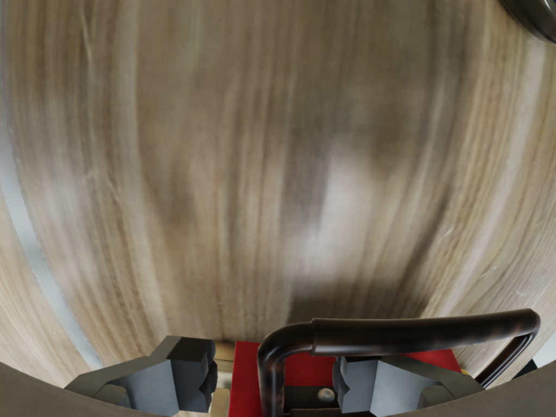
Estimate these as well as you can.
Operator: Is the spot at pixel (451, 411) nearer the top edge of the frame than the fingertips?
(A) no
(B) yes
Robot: (A) no
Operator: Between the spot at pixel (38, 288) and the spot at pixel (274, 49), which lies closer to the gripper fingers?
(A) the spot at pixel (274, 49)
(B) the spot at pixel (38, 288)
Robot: (A) the spot at pixel (274, 49)
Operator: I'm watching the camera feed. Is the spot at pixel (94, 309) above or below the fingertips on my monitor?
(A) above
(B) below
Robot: (A) above
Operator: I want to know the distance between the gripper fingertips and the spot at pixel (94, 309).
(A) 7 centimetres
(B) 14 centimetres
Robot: (B) 14 centimetres
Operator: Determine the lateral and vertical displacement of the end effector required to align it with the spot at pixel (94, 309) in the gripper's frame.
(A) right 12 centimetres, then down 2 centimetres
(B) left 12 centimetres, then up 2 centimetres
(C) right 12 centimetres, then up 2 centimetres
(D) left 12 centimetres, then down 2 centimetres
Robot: (D) left 12 centimetres, then down 2 centimetres
